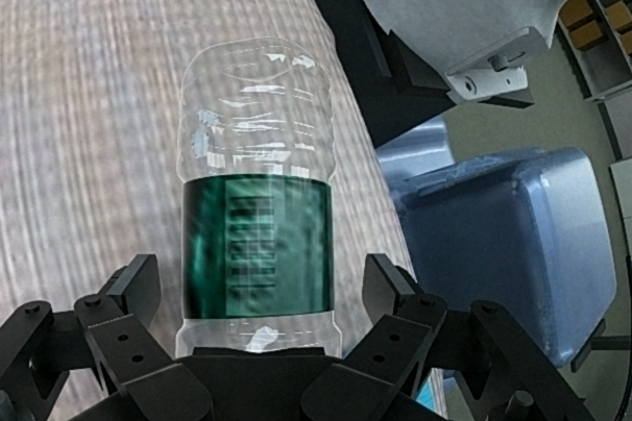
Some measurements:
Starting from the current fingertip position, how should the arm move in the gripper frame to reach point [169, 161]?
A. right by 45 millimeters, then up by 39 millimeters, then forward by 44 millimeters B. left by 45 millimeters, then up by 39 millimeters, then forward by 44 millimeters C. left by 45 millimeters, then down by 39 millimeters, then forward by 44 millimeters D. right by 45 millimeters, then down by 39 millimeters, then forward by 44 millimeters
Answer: B.
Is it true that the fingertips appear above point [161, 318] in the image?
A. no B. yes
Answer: B.
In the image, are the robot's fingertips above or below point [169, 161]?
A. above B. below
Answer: B.
